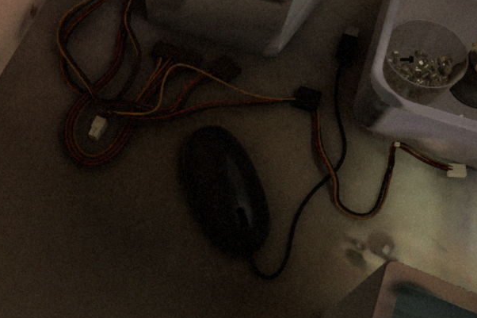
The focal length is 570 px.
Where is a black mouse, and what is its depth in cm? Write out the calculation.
Position in the image: (207, 171)
Edge pixels: (201, 127), (251, 252)
Apparent size = sqrt((251 - 201)^2 + (252 - 127)^2) = 135 px
Actual size: about 10.2 cm
Distance = focal length * actual size / apparent size = 570 * 10.2 / 135 = 43.1 cm
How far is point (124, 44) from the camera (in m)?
0.51
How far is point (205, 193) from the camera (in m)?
0.42
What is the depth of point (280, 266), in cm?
41.9
